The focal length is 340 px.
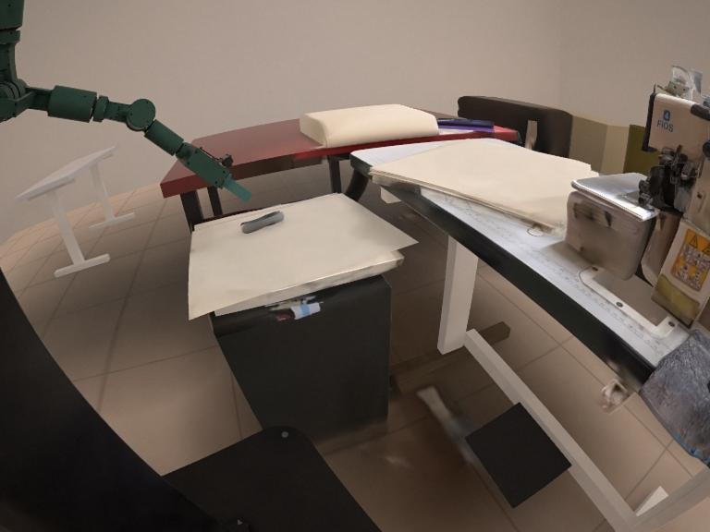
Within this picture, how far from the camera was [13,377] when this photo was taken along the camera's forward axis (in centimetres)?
10.0

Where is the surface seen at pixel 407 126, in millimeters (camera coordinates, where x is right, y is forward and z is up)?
(165, 995, 439)

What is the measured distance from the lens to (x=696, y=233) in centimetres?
22.4

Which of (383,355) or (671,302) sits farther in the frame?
(383,355)

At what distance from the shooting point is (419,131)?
100.9cm

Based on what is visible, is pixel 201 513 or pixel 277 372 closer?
pixel 201 513

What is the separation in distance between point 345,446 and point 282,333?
0.516 metres

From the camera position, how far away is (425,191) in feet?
1.881

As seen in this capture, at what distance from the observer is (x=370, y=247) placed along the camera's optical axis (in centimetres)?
68.0

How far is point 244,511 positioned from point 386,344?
1.474 feet

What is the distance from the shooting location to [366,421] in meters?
0.862

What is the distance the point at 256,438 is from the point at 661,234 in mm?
695

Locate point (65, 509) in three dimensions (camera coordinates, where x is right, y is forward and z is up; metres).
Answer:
(-0.139, 0.087, -0.117)

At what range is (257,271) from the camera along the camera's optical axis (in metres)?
0.629

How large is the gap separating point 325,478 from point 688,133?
694mm

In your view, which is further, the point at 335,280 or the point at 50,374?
the point at 335,280

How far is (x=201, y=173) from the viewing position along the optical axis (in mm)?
603
